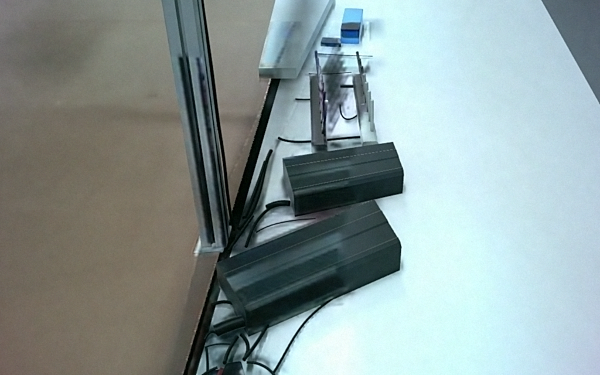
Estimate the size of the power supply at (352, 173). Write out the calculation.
Actual span ≈ 22.5 cm
Opposite edges: (286, 187), (401, 163)
Span in pixels = sqrt((401 - 286)^2 + (187 - 163)^2) = 117 px
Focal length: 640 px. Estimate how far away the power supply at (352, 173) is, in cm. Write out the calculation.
Depth = focal length * actual span / span in pixels = 640 * 22.5 / 117 = 123.1 cm
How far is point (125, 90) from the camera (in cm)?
158.6
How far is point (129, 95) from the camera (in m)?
1.56
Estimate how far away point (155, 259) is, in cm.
107.8
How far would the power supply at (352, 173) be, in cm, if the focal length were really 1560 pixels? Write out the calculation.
Depth = focal length * actual span / span in pixels = 1560 * 22.5 / 117 = 300.0 cm
